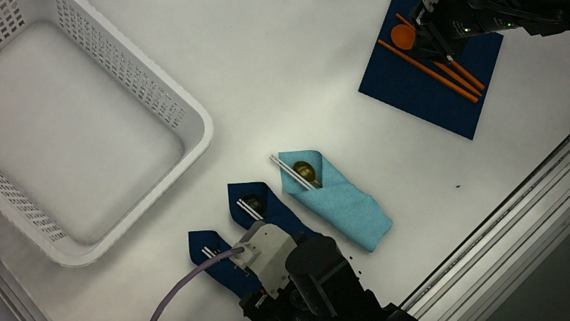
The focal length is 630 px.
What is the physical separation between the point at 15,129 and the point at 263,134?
352mm

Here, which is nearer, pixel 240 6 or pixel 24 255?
pixel 24 255

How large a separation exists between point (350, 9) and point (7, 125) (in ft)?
1.81

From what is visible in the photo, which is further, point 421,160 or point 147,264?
point 421,160

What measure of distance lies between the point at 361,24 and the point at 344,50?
5.6 cm

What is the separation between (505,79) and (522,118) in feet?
0.23

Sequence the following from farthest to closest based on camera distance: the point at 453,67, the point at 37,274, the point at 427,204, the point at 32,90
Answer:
the point at 453,67 > the point at 427,204 > the point at 32,90 > the point at 37,274

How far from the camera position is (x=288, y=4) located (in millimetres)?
1003

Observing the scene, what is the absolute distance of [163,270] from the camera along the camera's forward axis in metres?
0.87

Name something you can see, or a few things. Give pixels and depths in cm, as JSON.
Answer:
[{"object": "orange chopstick", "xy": [468, 77], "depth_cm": 101.6}, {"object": "dark blue napkin", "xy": [422, 97], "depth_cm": 99.9}, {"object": "light blue rolled napkin", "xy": [363, 216], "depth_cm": 91.1}, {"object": "white plastic basket", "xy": [68, 133], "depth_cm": 88.9}]

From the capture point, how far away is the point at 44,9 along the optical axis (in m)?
0.90

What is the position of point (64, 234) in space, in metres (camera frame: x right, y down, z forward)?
(-0.297, 0.100, 0.843)

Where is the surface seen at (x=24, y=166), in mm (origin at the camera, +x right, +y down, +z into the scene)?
(-361, 8, 868)

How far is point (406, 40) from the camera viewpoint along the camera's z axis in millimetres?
1018

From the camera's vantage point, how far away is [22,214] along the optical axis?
766mm

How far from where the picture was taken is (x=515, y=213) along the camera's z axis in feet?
3.22

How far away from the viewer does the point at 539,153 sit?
101.5 centimetres

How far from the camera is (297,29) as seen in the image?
3.263 ft
